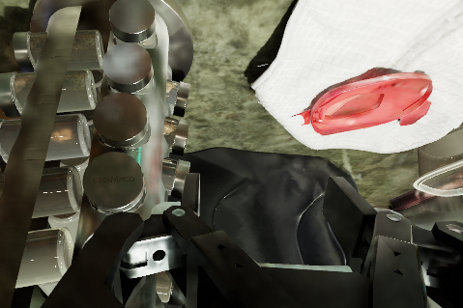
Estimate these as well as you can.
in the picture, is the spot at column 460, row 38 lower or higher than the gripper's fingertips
Higher

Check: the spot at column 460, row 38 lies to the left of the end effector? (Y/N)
N

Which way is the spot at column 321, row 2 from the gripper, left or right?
Right

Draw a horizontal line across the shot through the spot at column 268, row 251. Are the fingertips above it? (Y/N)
Y

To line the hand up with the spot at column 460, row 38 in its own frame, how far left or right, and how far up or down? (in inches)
Right: 11.2 inches; up: 2.8 inches

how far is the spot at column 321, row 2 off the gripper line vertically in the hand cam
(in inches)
Up: 4.3 inches

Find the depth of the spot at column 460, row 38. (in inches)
~15.4 inches

